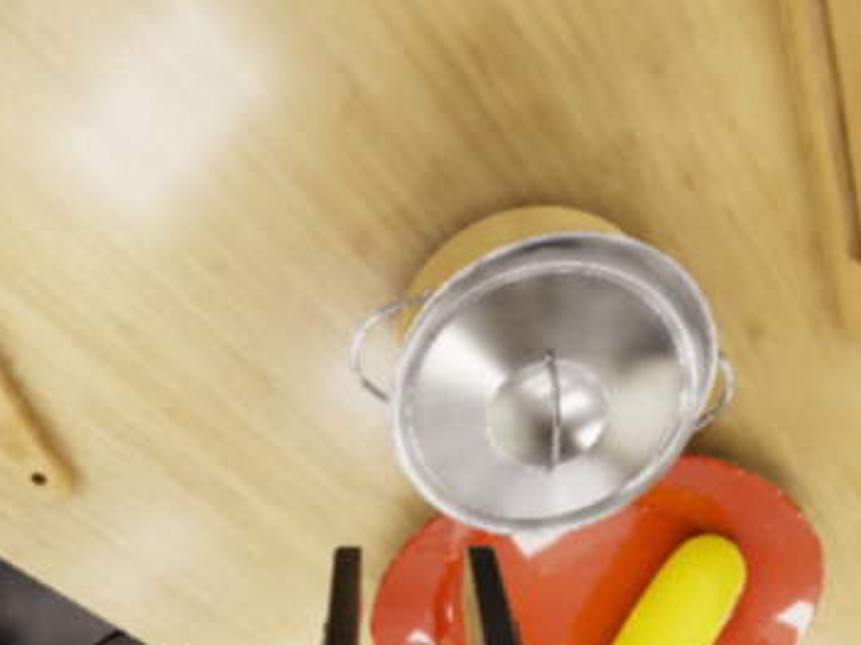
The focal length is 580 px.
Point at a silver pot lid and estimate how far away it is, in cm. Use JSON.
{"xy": [545, 403], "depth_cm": 22.3}
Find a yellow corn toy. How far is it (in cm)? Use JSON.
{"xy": [665, 641], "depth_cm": 32.2}
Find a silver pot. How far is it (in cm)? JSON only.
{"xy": [533, 224], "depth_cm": 20.8}
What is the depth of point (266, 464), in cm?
30.8
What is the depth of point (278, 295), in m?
0.259
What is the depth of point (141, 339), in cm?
27.0
